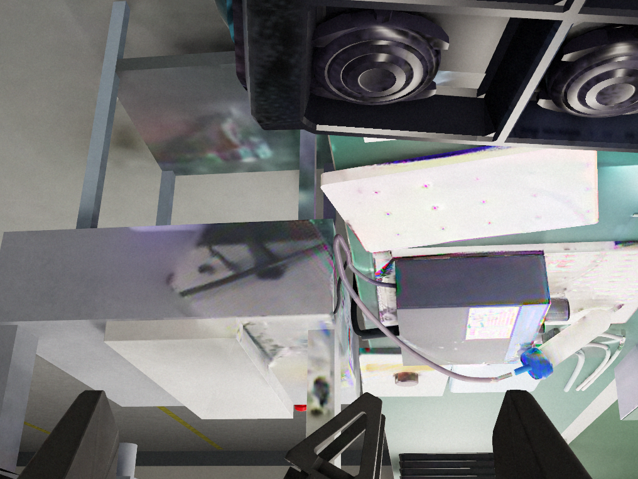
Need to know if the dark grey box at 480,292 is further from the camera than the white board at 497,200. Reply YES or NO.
YES
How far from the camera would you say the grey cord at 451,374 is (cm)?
90.4
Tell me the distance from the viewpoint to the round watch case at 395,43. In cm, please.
21.7
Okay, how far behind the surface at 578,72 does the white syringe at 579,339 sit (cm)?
67.9
